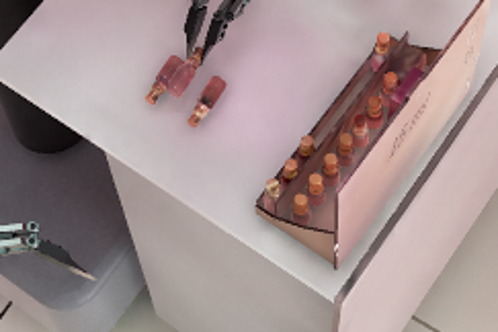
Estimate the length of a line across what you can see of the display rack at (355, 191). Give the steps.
Real size ≈ 10.4 cm
Edges: (348, 81), (430, 143)
Apparent size = √((430 - 348)² + (143 - 81)²) = 103 px
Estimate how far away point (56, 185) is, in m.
1.848
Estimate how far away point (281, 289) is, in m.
1.393
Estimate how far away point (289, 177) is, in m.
1.207
